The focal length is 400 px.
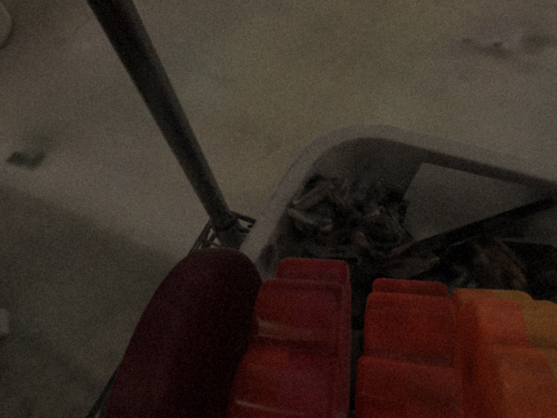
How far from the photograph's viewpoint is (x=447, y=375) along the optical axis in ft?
0.388

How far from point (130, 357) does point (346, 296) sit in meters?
0.084

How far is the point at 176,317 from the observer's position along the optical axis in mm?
136

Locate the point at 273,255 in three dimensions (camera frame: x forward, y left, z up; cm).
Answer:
(27.6, 0.3, -3.2)

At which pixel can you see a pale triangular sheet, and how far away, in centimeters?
(441, 206), 25.3 centimeters

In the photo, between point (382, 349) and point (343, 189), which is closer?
point (382, 349)

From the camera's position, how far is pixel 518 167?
0.856 feet

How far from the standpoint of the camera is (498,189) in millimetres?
249

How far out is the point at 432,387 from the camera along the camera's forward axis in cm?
11.7

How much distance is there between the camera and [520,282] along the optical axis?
221 mm

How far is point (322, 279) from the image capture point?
16.6cm

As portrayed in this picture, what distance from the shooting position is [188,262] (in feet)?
0.534

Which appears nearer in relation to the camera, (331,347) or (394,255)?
(331,347)

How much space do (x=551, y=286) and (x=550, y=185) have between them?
6.9 centimetres

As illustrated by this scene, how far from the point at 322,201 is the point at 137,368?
0.170 m

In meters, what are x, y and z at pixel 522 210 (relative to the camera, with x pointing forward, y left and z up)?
(0.245, -0.149, -0.001)

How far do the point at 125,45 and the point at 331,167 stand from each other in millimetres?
164

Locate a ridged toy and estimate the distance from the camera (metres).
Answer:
[407, 379], 0.120 metres

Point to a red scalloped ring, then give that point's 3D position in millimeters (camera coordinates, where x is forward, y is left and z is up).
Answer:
(296, 357), at (127, -6, -47)

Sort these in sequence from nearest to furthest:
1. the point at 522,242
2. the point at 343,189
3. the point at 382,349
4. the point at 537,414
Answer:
the point at 537,414 < the point at 382,349 < the point at 522,242 < the point at 343,189
